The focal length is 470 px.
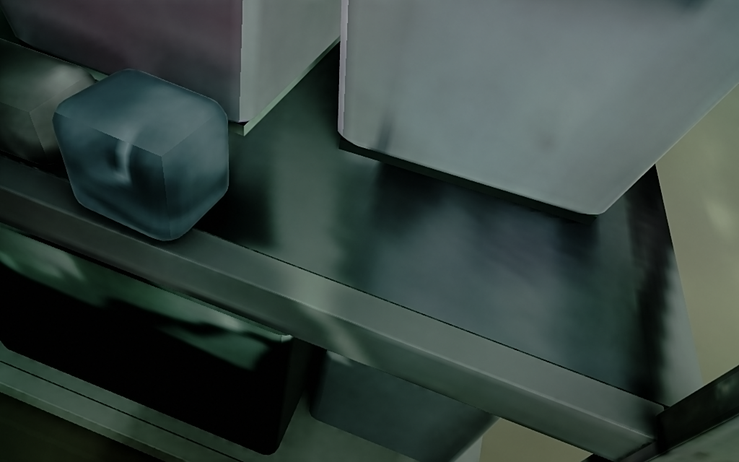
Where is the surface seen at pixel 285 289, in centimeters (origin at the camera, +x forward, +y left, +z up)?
(37.6, 6.7, -4.7)

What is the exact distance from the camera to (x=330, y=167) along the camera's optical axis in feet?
1.610

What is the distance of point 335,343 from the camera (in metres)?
0.397

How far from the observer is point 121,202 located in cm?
35.2

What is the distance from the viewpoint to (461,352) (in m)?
0.368

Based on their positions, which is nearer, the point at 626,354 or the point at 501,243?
the point at 626,354

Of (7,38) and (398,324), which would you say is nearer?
(398,324)

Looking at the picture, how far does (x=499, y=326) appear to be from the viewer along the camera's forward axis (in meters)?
0.393

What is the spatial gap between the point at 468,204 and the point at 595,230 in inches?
5.50

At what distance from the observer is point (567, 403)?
1.165 feet

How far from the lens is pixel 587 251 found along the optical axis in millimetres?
477

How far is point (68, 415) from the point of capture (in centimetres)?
82.7

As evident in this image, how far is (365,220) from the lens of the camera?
44.7 centimetres

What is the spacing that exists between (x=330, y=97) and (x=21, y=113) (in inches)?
12.42

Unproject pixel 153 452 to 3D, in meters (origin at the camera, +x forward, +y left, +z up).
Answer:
(0.820, 0.376, -0.385)

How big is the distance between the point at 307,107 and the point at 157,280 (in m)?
0.261

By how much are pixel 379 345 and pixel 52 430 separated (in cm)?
88.7

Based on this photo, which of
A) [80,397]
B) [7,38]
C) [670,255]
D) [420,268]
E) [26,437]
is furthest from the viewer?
[26,437]

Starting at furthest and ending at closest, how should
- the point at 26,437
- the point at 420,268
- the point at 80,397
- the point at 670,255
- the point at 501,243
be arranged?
the point at 26,437 > the point at 80,397 > the point at 670,255 > the point at 501,243 > the point at 420,268

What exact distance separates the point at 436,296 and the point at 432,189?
13.8 centimetres

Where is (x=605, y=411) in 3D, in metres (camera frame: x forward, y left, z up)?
(0.357, -0.179, -0.136)

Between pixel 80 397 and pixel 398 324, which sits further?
pixel 80 397

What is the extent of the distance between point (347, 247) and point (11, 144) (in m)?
0.293
